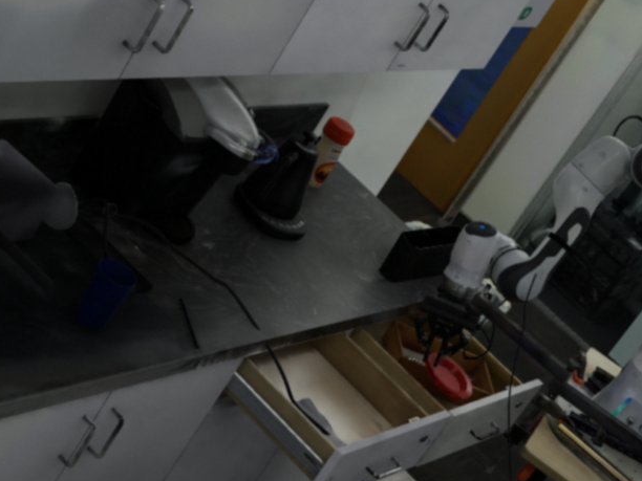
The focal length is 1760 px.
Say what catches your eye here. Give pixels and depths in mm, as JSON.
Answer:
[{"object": "black kettle", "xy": [283, 180], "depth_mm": 3954}, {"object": "red dish", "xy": [455, 383], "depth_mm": 4018}, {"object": "cabinet door", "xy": [378, 35], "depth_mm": 3704}]

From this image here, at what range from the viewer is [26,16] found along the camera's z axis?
2782 millimetres

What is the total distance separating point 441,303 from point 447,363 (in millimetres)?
230

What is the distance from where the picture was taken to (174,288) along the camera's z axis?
356.0 centimetres

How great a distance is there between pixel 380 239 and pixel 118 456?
41.33 inches

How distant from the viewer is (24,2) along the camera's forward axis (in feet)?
9.036

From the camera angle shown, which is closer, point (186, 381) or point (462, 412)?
point (186, 381)

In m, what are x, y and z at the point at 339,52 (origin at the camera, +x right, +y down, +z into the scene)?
(0.038, -0.388, 3.633)

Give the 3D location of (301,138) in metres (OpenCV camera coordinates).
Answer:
(-0.044, -0.230, 3.984)

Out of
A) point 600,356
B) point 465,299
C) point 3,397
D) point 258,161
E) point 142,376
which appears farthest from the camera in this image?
point 600,356

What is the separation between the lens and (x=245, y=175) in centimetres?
415.9

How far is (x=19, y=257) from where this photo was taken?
324.0cm

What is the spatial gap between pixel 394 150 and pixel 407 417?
4.379 ft

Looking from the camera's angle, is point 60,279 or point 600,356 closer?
point 60,279

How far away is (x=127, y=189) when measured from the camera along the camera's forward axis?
11.947ft

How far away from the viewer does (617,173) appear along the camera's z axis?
3852 mm

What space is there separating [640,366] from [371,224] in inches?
30.44

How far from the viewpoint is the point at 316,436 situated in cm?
355.6
